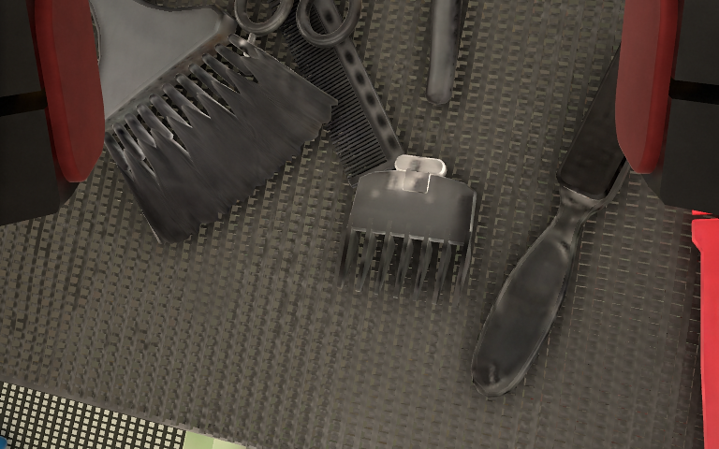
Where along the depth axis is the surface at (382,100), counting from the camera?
34.7 cm

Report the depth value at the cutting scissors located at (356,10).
34.6 cm

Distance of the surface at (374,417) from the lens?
33.4 cm

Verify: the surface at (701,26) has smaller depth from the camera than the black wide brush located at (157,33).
yes

